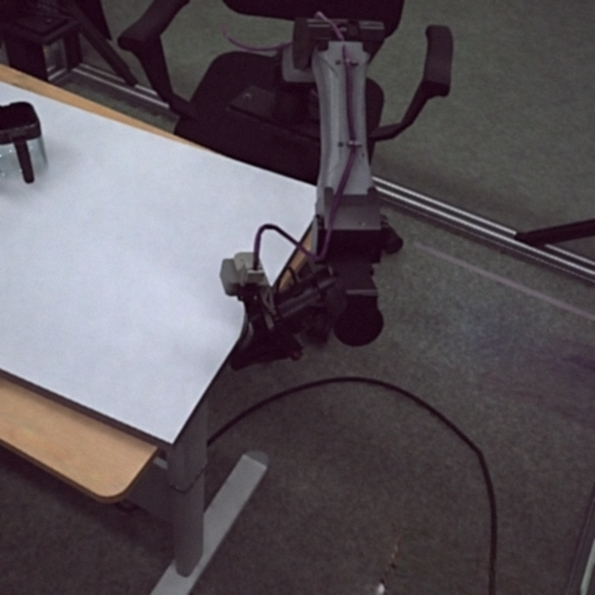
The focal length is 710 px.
Input: If I'm looking through this camera, how far away is the spot at pixel (364,296) in m?
Output: 0.78
Input: How far is the spot at pixel (19,578) from where the picture was taken in m?
Output: 1.34
Input: What is the direct line distance between the spot at pixel (364,296) and the spot at pixel (158,557) in m?
Output: 0.87
Input: Check which of the spot at pixel (180,76) and the spot at pixel (46,125) is farther from the camera.
Output: spot at pixel (180,76)
